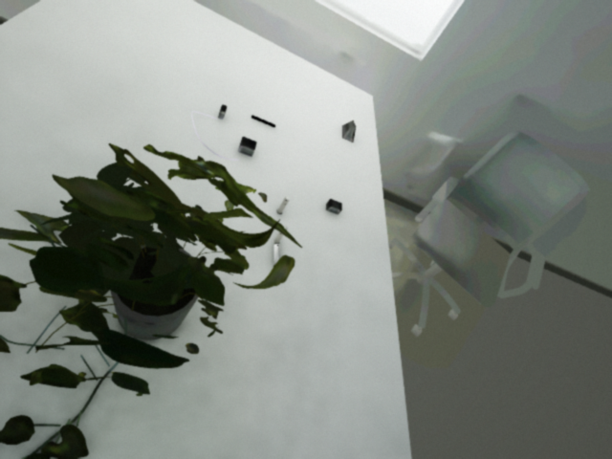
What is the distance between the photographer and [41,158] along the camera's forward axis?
0.713 meters

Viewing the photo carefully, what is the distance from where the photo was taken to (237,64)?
1242 mm

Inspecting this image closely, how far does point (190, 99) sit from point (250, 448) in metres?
0.933

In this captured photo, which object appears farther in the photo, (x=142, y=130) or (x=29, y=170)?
(x=142, y=130)

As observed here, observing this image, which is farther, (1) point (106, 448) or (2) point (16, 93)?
(2) point (16, 93)

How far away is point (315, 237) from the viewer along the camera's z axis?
0.914 m

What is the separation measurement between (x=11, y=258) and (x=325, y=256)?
64.9 cm

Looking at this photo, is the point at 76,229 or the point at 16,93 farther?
the point at 16,93

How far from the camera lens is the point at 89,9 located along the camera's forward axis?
1.062 m

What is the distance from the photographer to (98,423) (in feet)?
1.675

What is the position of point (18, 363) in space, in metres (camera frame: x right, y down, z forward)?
(-0.442, 0.207, 0.510)

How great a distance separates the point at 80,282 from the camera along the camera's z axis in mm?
364

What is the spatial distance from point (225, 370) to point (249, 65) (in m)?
1.106

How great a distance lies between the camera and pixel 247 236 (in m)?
0.419

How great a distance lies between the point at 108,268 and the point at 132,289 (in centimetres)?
4.1

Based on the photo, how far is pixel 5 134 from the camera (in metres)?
0.709

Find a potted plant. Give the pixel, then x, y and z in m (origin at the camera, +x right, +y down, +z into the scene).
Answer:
(89, 261), at (-0.231, 0.034, 0.354)

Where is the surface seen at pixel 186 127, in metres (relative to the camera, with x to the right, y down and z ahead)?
(-0.340, -0.291, 0.946)
